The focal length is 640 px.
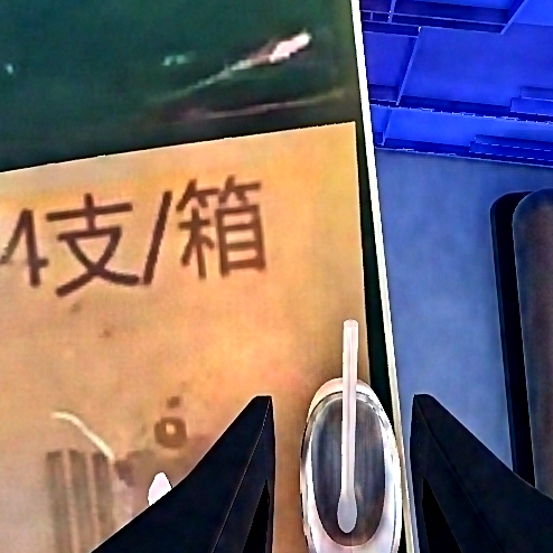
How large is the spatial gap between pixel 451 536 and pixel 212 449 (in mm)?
40

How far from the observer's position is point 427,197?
3.124 ft

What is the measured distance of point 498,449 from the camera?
93.4 centimetres

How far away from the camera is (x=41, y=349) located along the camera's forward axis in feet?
0.61

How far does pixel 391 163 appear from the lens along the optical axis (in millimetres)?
958

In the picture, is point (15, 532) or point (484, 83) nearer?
point (15, 532)

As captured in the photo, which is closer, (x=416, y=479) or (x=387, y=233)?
(x=416, y=479)

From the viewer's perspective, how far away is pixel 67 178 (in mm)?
187

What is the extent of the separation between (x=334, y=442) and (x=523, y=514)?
0.369 ft

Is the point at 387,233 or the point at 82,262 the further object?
the point at 387,233

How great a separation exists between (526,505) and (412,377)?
907 mm

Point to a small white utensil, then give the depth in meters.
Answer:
(349,374), 0.143 meters

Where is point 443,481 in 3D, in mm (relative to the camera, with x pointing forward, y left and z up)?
(84, -23, -28)

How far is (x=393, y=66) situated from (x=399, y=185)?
12.04 inches

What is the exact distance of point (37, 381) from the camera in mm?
186

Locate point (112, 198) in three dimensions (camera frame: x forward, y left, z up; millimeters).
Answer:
(186, 47, 22)

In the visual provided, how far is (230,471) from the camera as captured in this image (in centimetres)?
8.0

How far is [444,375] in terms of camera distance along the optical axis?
0.94m
